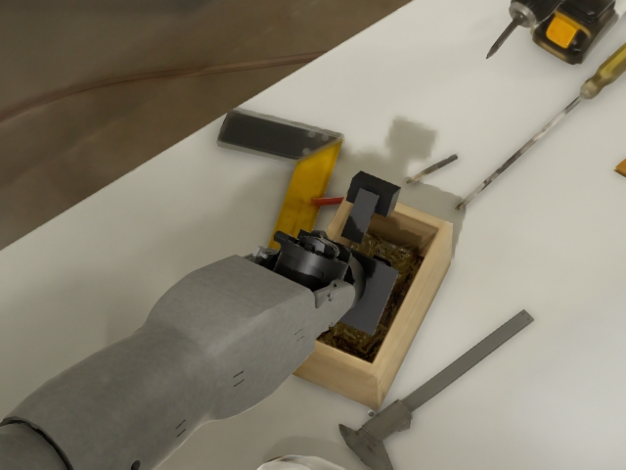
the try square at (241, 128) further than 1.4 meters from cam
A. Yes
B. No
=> A
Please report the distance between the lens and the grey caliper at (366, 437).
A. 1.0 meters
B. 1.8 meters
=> B
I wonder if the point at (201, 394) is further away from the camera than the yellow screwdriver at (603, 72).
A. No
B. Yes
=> A
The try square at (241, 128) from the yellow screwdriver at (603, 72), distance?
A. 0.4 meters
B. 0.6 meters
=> A
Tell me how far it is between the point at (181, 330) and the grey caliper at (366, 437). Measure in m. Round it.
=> 0.4 meters
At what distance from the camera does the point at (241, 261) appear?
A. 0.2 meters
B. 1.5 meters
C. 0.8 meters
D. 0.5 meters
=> B
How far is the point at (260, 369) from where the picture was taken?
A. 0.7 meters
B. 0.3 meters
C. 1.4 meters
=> C
